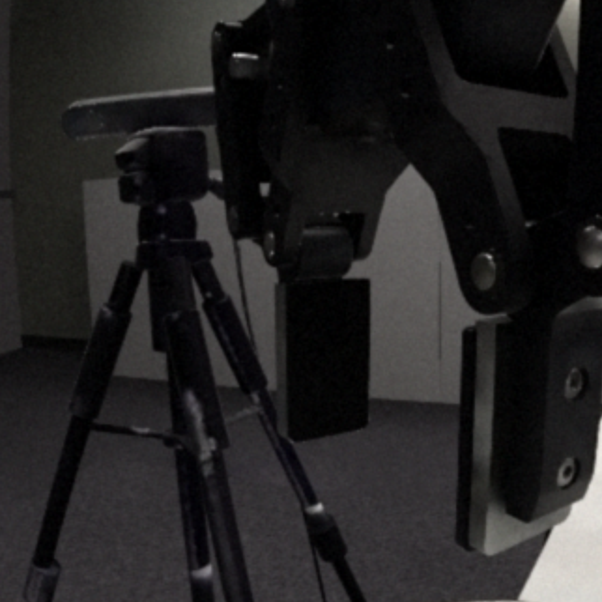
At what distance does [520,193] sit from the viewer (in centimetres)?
10.2

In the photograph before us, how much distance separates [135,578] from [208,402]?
4.622ft

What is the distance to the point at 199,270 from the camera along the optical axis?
58.8 centimetres

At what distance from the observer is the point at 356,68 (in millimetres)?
120

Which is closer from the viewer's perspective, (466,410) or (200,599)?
(466,410)

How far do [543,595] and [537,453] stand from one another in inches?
12.91

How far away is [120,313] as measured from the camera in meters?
0.568

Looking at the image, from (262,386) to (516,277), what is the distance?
1.833 feet

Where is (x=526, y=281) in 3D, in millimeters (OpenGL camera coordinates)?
(30, 3, -88)

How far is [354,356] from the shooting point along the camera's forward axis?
0.529 feet

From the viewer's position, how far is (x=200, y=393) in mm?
496

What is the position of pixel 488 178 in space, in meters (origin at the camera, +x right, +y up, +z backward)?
(0.025, 0.017, -0.089)

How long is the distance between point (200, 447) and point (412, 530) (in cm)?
157.7

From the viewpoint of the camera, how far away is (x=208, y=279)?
59.3cm

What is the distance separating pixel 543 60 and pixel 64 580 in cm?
186.9

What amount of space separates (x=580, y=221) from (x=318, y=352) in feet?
0.290

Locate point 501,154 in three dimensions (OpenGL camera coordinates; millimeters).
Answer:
(28, 21, -92)

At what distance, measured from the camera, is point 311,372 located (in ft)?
0.513

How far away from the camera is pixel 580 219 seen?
76 mm
